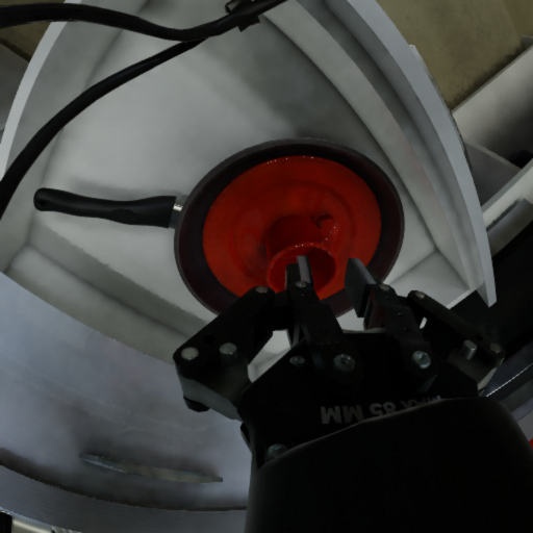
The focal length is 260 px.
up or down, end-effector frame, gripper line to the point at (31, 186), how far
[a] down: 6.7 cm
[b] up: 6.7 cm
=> b
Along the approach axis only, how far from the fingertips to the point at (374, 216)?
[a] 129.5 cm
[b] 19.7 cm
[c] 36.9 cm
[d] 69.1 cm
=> b
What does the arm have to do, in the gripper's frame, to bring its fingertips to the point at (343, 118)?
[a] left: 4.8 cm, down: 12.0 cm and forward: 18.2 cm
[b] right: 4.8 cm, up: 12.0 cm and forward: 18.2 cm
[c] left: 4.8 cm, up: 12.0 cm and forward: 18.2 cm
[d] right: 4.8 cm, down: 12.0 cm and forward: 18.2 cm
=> b
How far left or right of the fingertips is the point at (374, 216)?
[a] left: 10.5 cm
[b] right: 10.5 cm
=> b
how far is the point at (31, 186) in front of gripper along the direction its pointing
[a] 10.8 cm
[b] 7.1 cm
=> a
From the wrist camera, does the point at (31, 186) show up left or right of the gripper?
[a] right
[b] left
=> b
